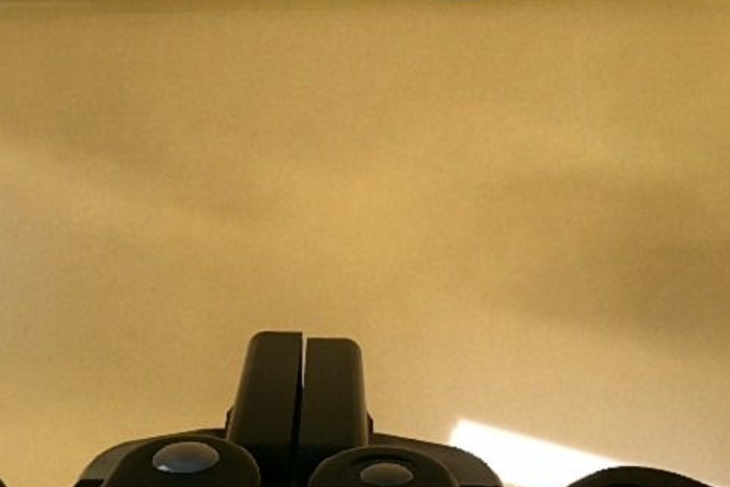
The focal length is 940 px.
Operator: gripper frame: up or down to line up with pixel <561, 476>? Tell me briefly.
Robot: It's down.
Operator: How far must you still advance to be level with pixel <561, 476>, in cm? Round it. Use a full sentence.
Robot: Counting only the direction the gripper points, pixel <561, 476> is ahead of the jaw tips by 7 centimetres.
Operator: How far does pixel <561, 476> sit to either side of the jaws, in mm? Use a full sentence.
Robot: The left/right gap between the gripper fingers and pixel <561, 476> measures 51 millimetres right.
